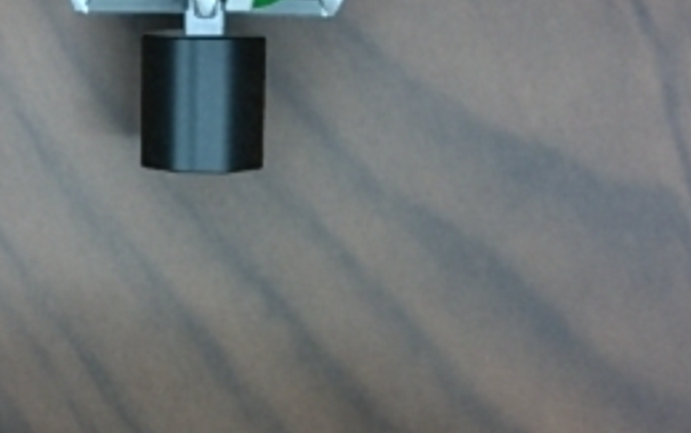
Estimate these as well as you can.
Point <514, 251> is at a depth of 183 mm.
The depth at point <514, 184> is 182 mm.
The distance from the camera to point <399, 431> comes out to 185 mm.
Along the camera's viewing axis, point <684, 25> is 181 mm out.
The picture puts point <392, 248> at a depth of 182 mm.
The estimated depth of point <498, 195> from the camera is 182 mm.
